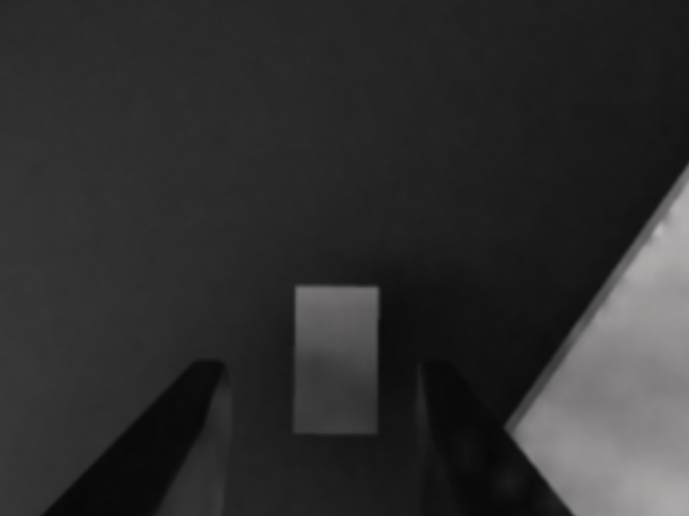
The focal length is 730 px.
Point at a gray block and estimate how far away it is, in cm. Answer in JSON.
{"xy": [341, 312], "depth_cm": 10.4}
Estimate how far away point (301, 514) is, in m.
0.13
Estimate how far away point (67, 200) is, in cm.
13.2
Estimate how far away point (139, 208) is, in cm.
13.1
